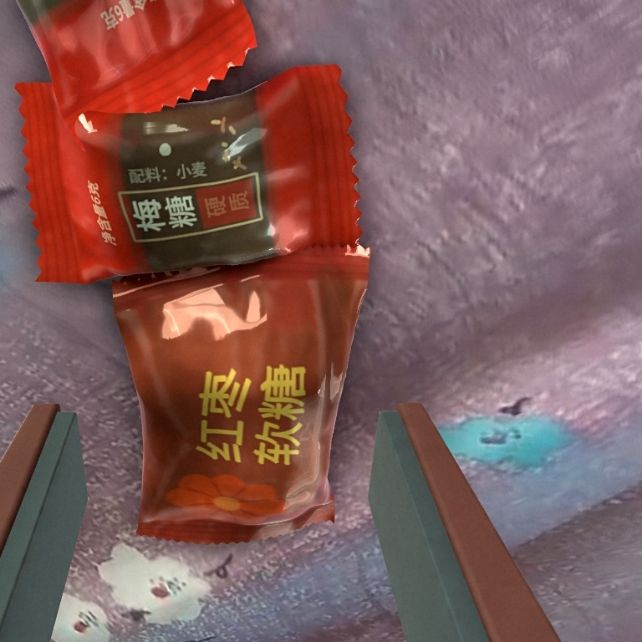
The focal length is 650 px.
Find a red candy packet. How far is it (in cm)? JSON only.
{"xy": [239, 159], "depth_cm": 11.2}
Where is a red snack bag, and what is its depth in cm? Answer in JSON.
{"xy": [238, 420], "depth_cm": 12.3}
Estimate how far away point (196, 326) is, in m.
0.12
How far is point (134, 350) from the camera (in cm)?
12.5
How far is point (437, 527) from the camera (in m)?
0.08
